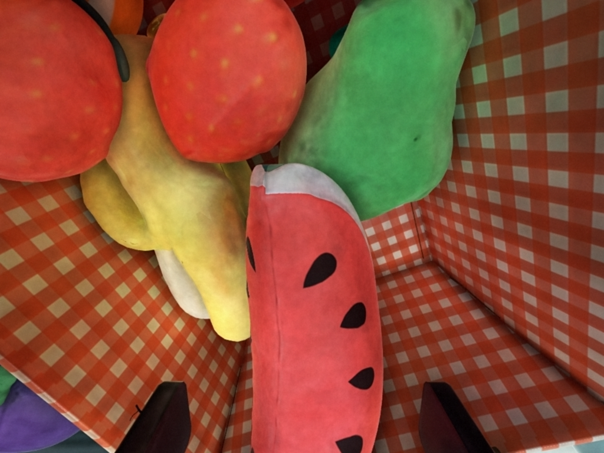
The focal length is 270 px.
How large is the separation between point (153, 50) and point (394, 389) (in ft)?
0.519

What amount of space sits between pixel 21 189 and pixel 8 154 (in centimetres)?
3.3

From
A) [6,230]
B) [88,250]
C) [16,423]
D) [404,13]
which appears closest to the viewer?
[404,13]

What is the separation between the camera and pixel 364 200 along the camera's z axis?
0.093 meters

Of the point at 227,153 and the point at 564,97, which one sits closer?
the point at 564,97

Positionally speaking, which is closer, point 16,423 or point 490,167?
point 490,167

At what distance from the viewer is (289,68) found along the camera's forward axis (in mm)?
76

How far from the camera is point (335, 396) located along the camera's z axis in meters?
0.086

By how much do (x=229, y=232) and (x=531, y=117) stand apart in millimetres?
100

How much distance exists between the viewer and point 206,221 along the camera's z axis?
3.93 inches

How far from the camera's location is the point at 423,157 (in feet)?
0.280

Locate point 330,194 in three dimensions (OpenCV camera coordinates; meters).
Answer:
(0.008, -0.009, 0.079)

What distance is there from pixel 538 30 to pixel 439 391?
0.094 metres

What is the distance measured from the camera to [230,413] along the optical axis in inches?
5.78

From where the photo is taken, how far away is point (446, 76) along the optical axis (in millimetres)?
70

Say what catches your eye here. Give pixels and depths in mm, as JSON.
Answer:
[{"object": "plush strawberry", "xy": [239, 59], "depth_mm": 70}, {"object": "watermelon toy", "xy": [320, 284], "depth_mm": 81}]

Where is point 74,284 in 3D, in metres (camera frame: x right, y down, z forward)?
(-0.084, 0.021, 0.101)

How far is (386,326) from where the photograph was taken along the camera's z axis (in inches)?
5.83
